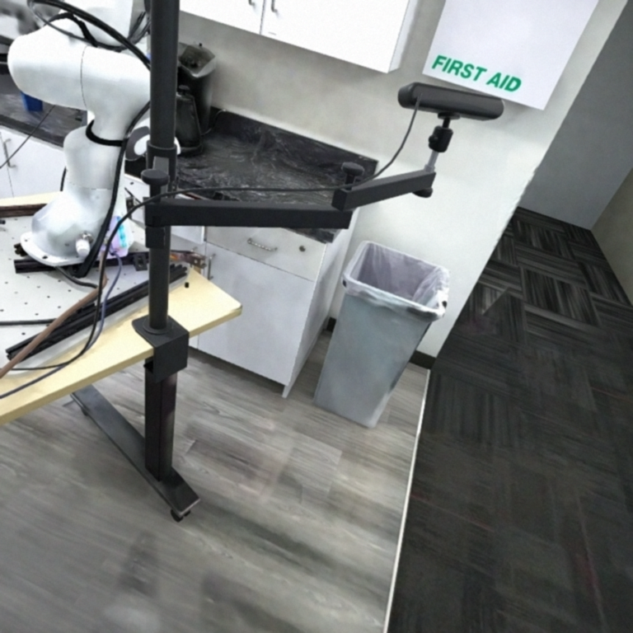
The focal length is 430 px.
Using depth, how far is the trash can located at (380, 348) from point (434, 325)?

0.64 meters

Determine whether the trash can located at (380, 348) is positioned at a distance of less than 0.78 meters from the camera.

No

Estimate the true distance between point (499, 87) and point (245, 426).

1.58 meters

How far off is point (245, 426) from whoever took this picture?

1.79 meters

